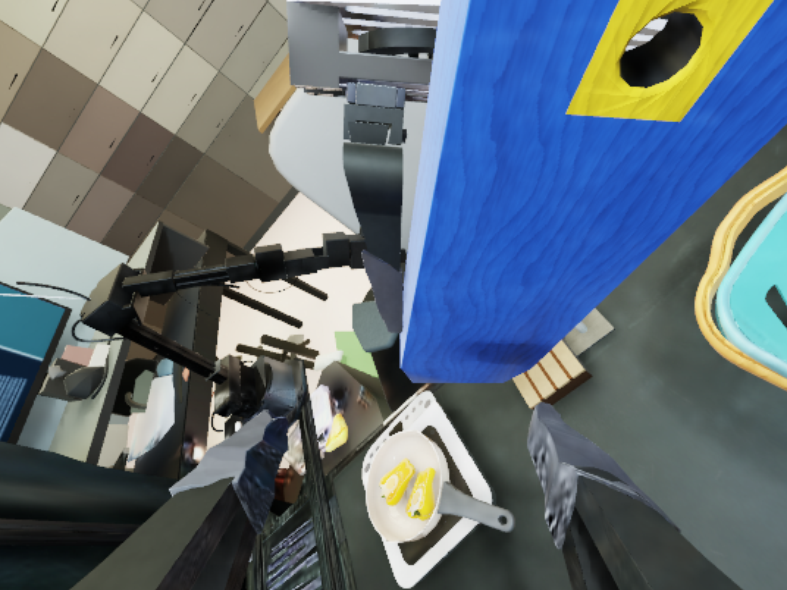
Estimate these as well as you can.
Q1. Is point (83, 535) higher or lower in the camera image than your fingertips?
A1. lower

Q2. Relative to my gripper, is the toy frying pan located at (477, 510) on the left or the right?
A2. right

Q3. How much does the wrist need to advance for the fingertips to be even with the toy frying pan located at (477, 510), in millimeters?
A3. 143

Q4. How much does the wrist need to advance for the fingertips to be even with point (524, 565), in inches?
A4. 4.9

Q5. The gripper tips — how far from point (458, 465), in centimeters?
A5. 37.4

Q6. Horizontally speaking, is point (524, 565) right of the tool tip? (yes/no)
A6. yes

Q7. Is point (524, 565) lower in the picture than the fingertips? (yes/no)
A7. yes

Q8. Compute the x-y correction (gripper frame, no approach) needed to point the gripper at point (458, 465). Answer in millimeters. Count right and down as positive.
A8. (51, 305)

